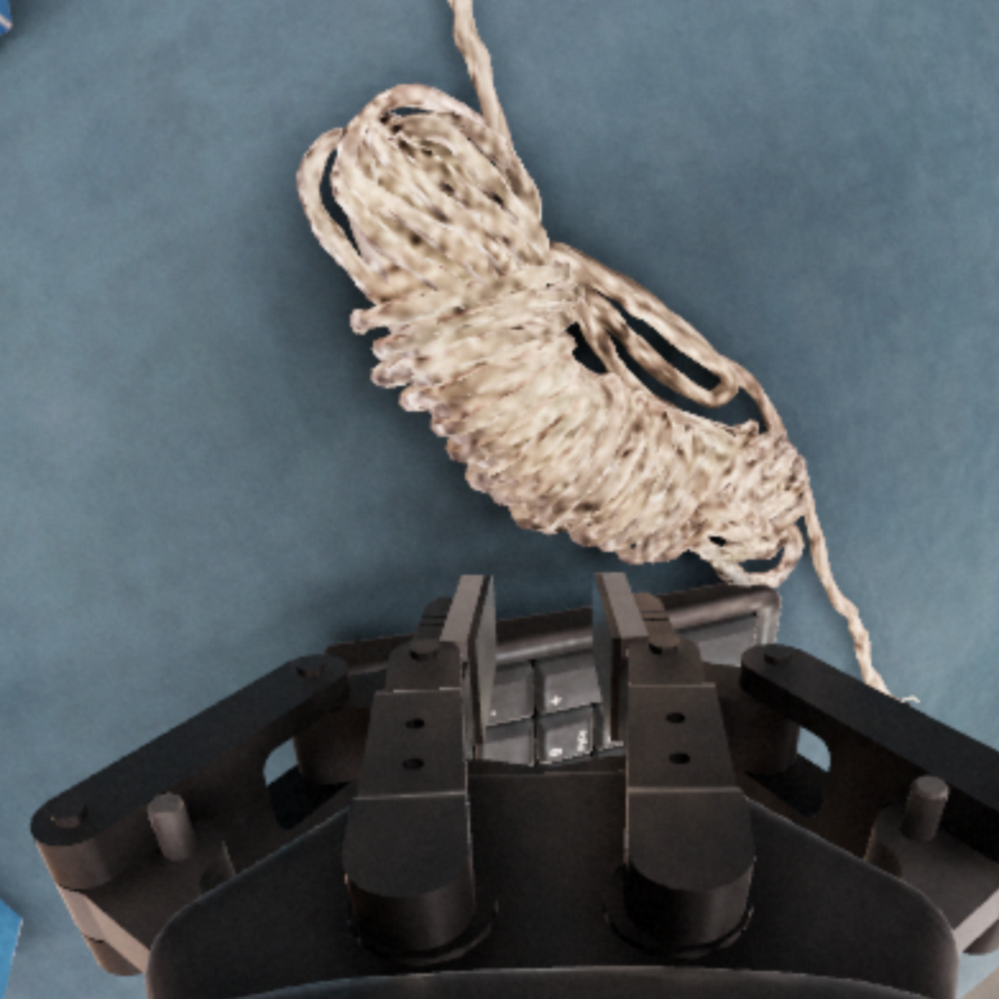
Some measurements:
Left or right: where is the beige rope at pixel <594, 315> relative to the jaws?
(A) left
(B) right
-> (B) right
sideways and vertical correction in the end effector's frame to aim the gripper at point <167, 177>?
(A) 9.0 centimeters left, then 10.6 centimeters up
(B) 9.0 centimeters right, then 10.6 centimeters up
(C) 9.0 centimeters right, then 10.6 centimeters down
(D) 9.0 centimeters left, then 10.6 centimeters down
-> (A) 9.0 centimeters left, then 10.6 centimeters up
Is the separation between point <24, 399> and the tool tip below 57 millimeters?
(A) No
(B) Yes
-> (A) No
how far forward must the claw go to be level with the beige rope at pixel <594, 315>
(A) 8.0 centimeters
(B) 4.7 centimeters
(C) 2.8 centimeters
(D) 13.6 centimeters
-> (B) 4.7 centimeters
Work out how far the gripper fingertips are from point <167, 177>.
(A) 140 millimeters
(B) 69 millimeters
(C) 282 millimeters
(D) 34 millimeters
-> (A) 140 millimeters
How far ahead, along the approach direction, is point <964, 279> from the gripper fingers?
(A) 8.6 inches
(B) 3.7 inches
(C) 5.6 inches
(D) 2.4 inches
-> (B) 3.7 inches
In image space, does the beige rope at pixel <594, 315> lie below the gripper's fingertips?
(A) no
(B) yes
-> (A) no
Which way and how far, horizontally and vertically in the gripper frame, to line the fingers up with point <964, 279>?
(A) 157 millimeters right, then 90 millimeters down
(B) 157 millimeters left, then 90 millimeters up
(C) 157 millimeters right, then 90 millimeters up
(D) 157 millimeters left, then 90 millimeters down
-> (C) 157 millimeters right, then 90 millimeters up
